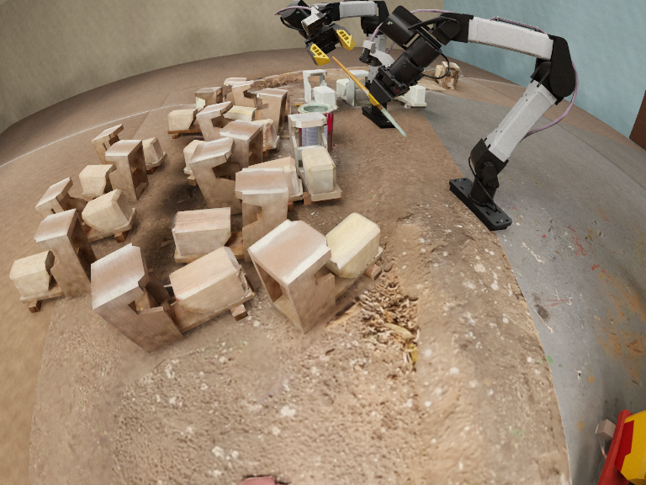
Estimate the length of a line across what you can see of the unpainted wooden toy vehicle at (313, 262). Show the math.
Real span: about 23.2 cm
Edge pixels: (269, 297), (369, 219)
Apparent span = sqrt((369 - 269)^2 + (297 - 219)^2) = 127 px
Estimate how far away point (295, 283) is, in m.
0.404
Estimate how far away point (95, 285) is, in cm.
36.4
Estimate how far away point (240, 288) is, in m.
0.511
